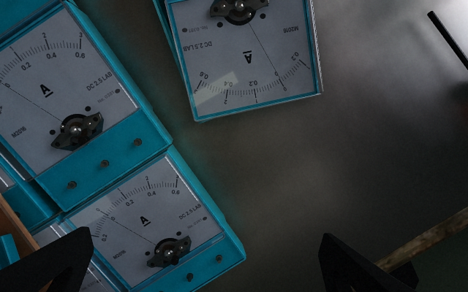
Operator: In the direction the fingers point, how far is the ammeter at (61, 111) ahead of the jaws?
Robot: 80 mm
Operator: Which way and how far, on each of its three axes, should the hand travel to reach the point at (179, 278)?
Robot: 33 mm to the left, 105 mm down, 60 mm forward
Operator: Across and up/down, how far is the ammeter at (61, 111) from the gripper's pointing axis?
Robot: 100 mm to the left, 34 mm up
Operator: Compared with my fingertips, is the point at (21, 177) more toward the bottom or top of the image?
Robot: top
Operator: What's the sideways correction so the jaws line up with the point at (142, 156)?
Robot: 54 mm to the left
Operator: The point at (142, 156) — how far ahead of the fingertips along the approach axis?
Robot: 83 mm
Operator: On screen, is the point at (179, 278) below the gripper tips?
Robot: yes
